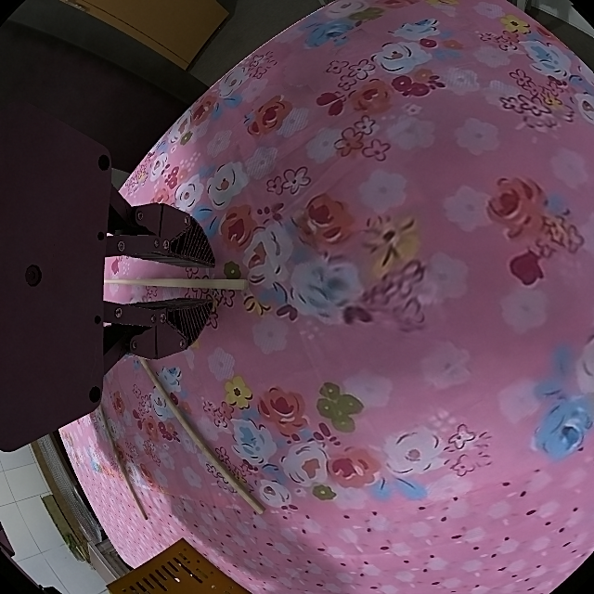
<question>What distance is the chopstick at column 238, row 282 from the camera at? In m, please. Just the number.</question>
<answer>0.181</answer>
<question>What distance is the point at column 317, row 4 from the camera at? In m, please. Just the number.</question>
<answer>0.929</answer>
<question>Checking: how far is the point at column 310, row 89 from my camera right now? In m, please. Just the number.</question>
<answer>0.164</answer>
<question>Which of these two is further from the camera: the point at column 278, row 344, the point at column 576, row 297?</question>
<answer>point at column 278, row 344</answer>
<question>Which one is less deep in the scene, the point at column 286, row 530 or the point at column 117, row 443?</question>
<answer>point at column 286, row 530</answer>
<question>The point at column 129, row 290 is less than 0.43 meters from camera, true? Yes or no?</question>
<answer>yes</answer>
